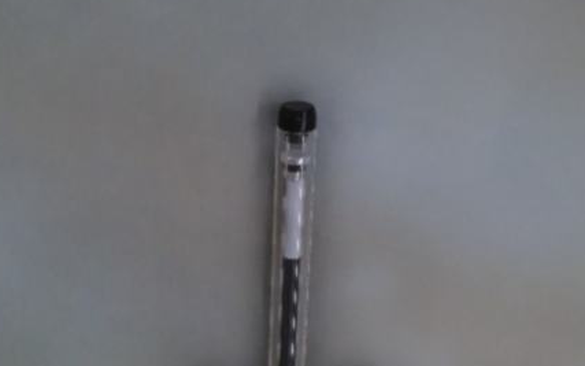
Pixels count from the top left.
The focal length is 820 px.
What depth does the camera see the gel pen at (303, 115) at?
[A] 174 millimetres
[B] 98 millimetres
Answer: A
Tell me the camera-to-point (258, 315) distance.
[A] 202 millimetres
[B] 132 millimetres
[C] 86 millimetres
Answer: A
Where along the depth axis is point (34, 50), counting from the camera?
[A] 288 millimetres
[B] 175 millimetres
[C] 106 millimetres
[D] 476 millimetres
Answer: B
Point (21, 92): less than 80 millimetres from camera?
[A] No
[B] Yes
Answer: A
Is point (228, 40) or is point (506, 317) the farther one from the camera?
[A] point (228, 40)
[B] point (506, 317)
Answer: B
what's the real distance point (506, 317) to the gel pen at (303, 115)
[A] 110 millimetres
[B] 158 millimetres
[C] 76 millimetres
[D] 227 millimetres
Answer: C
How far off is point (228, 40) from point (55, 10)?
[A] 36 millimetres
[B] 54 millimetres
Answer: A
